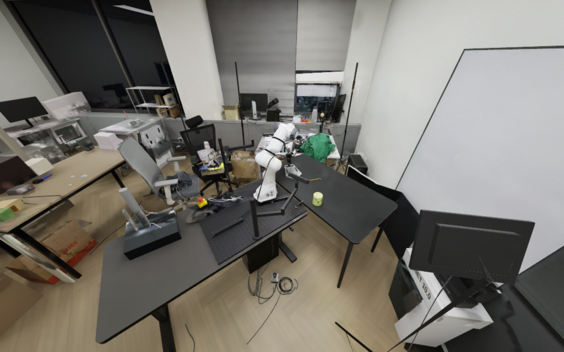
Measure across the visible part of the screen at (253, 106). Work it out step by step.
Real size ≈ 49.3 cm
Opposite edges: (253, 93), (253, 119)
Size in the image = 119 - 93 = 26 px
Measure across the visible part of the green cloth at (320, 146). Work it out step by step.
Real size ≈ 40.9 cm
Opposite edges: (307, 140), (331, 152)
Size in the image = sqrt((331 - 307)^2 + (152 - 140)^2) = 27 px
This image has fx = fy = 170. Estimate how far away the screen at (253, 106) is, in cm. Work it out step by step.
Depth = focal length * real size / size in the image = 170 * 49.3 / 26 = 322.3 cm
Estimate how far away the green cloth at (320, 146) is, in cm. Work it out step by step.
Depth = focal length * real size / size in the image = 170 * 40.9 / 27 = 257.5 cm
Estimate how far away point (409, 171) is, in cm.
187.9
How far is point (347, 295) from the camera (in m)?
1.684
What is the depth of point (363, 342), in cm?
140.7
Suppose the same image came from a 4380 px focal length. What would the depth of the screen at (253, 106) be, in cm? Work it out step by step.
Depth = focal length * real size / size in the image = 4380 * 49.3 / 26 = 8305.2 cm
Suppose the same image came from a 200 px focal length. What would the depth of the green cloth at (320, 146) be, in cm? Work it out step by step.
Depth = focal length * real size / size in the image = 200 * 40.9 / 27 = 303.0 cm
